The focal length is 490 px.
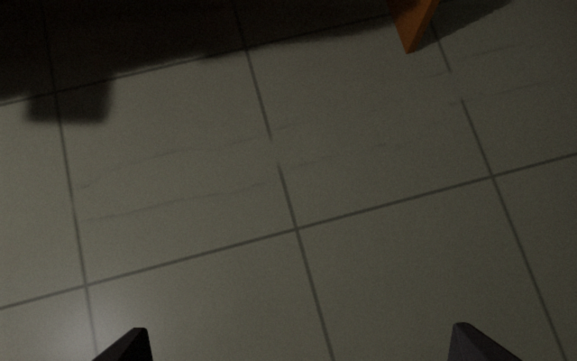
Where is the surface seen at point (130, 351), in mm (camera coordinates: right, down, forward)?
(-29, 32, 92)

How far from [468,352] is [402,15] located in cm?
79.0

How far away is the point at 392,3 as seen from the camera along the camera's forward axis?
836 mm

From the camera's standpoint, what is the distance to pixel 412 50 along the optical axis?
82.6cm

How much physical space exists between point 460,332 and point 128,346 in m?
0.06

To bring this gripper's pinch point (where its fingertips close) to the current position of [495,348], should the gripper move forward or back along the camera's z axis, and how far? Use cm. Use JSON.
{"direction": "back", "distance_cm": 1.7}

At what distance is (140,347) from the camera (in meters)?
0.10

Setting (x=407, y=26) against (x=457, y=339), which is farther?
(x=407, y=26)

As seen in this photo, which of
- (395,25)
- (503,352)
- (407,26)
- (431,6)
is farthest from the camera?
(395,25)

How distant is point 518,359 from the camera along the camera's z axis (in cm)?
8.4

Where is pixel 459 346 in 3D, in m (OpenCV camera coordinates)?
(0.034, 0.033, 0.099)

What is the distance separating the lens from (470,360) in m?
0.09

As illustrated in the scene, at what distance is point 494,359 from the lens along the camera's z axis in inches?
3.31

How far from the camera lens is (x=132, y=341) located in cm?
9.5

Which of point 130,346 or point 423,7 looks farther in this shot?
point 423,7

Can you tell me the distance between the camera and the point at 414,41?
0.80m

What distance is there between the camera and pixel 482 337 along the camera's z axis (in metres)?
0.09

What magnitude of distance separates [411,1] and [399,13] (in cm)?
5.8

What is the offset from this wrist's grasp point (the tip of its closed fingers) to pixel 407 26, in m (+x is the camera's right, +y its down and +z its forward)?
(0.190, -0.283, 0.692)

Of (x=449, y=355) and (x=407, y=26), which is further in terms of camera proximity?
(x=407, y=26)

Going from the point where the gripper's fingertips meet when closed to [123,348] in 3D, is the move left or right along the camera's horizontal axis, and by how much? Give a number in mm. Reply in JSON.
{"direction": "left", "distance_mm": 33}

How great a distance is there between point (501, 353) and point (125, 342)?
69mm

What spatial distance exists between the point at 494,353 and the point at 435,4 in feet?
2.31

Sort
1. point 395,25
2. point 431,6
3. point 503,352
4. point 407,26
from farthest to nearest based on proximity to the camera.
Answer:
point 395,25 > point 407,26 > point 431,6 > point 503,352

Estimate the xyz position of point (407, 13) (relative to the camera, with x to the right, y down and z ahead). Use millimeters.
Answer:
(189, -265, 788)

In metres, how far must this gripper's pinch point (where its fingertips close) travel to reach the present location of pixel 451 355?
0.03
